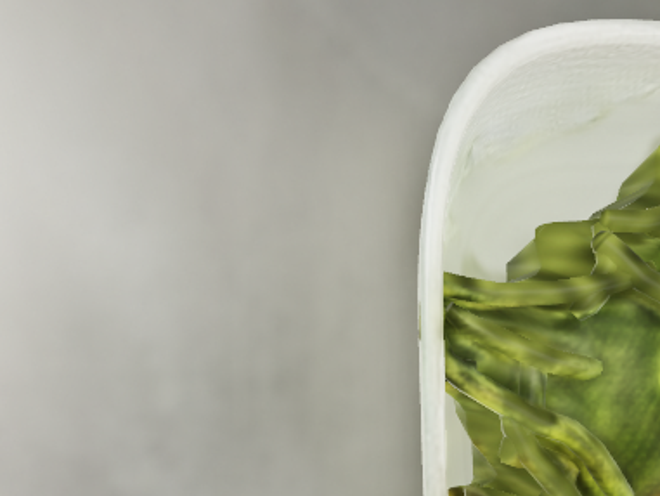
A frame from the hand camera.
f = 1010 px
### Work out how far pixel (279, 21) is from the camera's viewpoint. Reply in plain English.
It's 225 mm away.

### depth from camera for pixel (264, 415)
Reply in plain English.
Approximately 222 mm.

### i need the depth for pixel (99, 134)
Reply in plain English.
Pixel (99, 134) sits about 212 mm away.

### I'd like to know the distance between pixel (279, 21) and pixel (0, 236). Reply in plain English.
74 mm or so.

